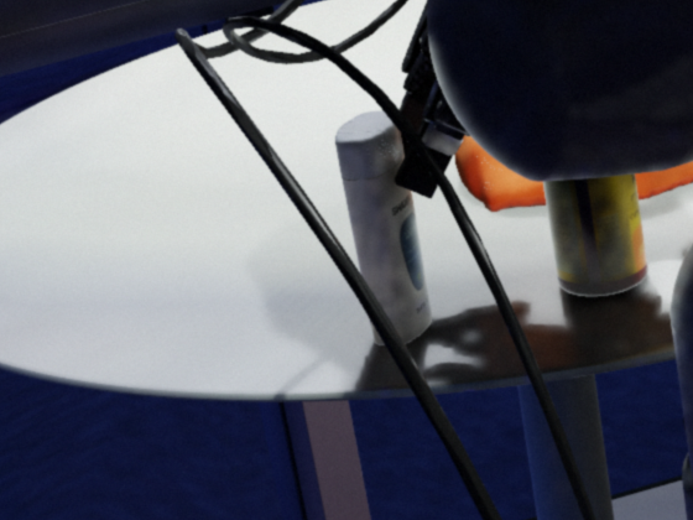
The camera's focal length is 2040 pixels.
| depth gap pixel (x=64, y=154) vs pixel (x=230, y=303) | 0.4 m |
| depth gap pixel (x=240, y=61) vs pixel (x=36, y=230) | 0.3 m |
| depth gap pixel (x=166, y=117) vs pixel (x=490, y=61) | 0.9 m |
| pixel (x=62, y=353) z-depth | 1.2 m |
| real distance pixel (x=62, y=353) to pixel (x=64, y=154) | 0.4 m |
